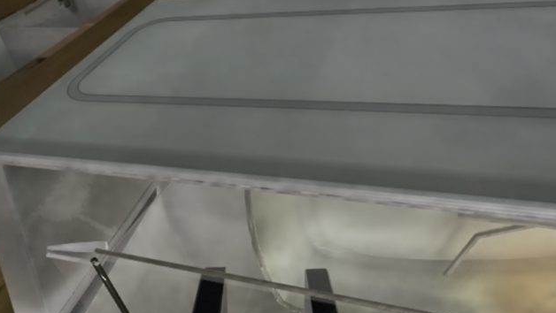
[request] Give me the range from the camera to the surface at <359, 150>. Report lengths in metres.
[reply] The surface at <359, 150> lies at roughly 0.085 metres from the camera.
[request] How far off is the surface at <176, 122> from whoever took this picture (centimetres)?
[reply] The range from the camera to the surface at <176, 122> is 10.2 centimetres.
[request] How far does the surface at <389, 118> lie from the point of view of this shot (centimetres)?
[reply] In this image, the depth of the surface at <389, 118> is roughly 9.1 centimetres.
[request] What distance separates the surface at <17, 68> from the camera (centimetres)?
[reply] From where the picture was taken, the surface at <17, 68> is about 132.9 centimetres away.
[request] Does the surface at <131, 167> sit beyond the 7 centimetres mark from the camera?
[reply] Yes
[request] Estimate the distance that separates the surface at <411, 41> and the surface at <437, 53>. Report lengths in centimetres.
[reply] The surface at <411, 41> and the surface at <437, 53> sit about 0.8 centimetres from each other.
